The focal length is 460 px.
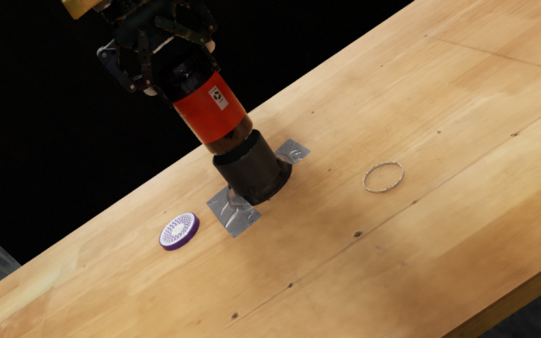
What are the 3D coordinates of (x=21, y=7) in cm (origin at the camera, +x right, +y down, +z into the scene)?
(-49.7, -32.2, 91.2)

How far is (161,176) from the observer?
86.3cm

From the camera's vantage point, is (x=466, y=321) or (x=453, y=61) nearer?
(x=466, y=321)

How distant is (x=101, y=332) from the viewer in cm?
59.6

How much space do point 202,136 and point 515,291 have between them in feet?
1.279

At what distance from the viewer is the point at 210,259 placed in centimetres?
59.3

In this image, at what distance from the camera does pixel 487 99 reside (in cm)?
55.1

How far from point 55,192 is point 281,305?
2.763ft

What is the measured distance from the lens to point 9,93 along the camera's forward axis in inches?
38.57

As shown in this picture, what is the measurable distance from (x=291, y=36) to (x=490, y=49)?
21.98 inches

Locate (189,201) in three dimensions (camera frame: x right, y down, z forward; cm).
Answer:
(-13.0, 5.2, 73.7)

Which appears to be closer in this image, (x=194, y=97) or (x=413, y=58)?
(x=194, y=97)

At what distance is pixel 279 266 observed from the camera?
0.519 m

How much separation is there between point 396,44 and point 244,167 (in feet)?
1.200

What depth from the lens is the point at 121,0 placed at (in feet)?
1.604

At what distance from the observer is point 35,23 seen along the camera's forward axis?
3.055 ft

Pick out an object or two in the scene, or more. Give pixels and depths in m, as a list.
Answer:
- jar [189, 90]: 0.555 m

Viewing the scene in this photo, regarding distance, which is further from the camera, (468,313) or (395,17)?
(395,17)
